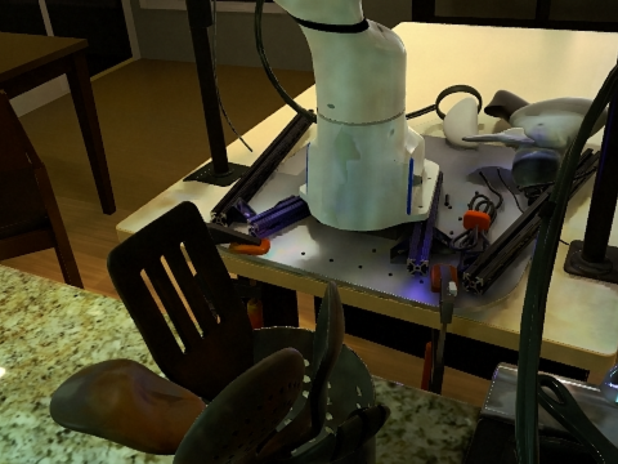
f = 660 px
From the camera's viewpoint, is the perforated spoon at column 271, row 391 closer in than the slotted turner at column 220, row 351?
1: No
2: Yes
-> 2
hey which is further back, the spot at column 307, row 313 or the brown spoon at column 125, row 386
1: the spot at column 307, row 313
2: the brown spoon at column 125, row 386
-> 1
Would you say the spot at column 241, row 335 sits under 20cm away from the camera?
1: Yes
2: No
-> 2
Looking at this photo, what's the depth of the spot at column 345, row 237?
1: 149.4cm
2: 89.2cm
-> 2
